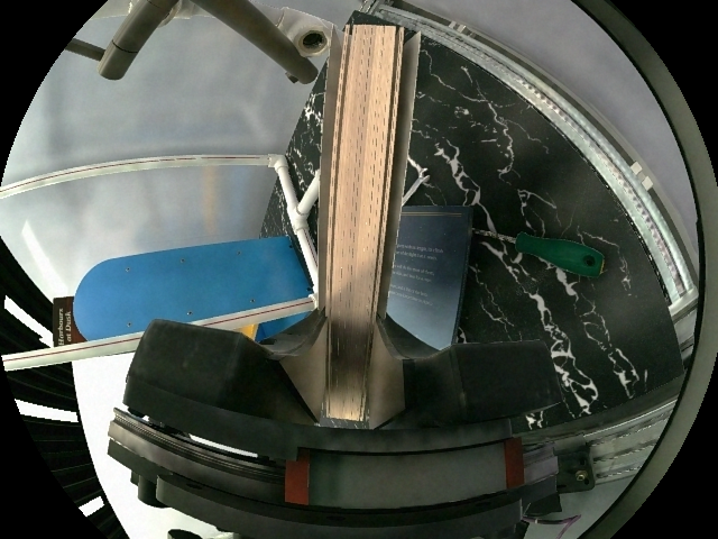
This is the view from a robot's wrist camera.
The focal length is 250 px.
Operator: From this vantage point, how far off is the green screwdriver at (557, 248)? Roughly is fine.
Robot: 6 inches
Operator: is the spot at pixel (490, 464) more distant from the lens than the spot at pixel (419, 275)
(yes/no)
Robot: No
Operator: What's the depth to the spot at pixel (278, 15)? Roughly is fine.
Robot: 6 inches
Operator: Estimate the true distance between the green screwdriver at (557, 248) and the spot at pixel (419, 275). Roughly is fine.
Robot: 6 inches
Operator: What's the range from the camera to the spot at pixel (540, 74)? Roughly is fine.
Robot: 8 inches
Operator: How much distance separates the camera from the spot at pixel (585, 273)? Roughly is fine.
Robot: 6 inches
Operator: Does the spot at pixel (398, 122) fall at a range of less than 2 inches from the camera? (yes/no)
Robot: No
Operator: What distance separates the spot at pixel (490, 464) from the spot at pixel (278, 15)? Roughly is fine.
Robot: 12 inches
